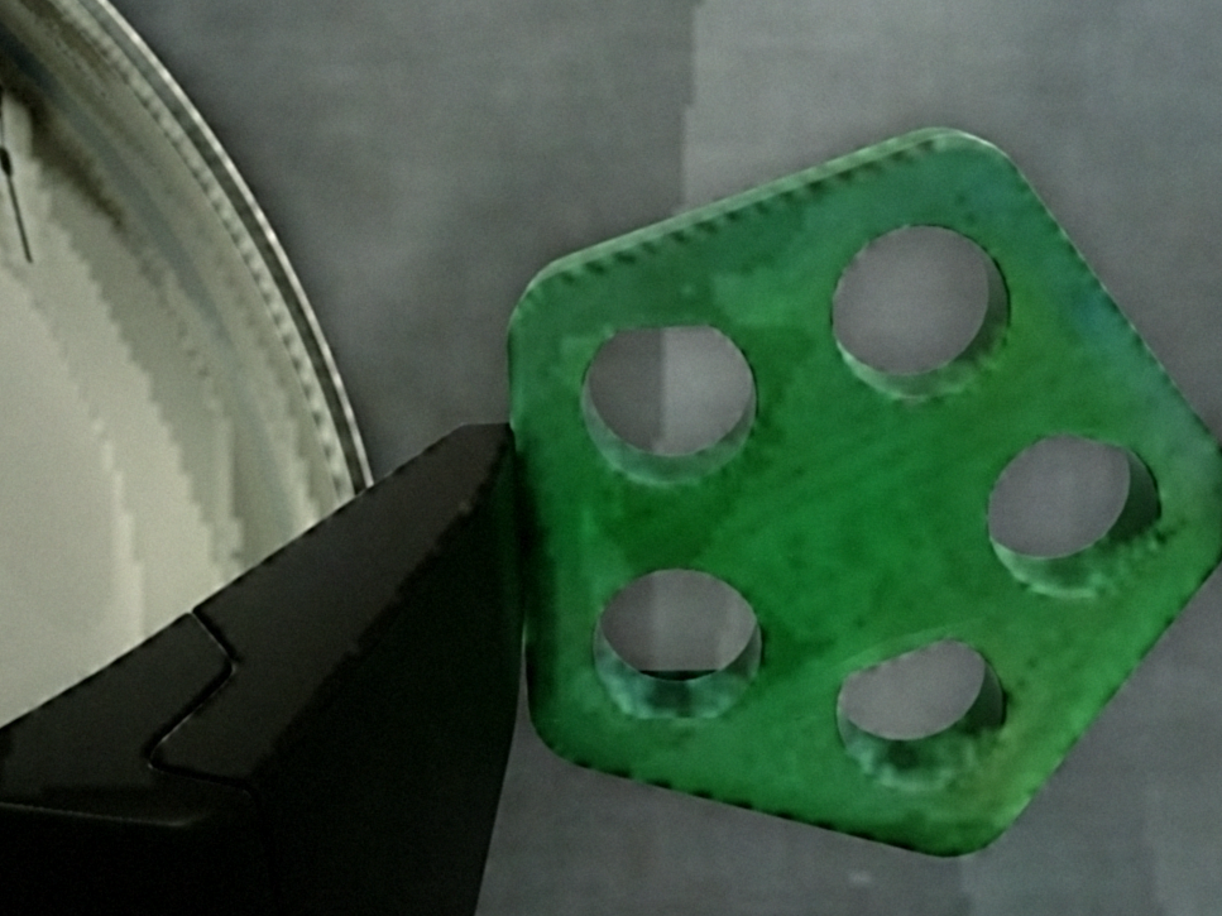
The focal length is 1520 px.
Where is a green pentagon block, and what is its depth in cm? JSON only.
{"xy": [776, 502], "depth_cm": 10.6}
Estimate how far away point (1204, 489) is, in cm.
10.6
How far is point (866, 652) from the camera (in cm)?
10.9
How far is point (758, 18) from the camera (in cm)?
15.0
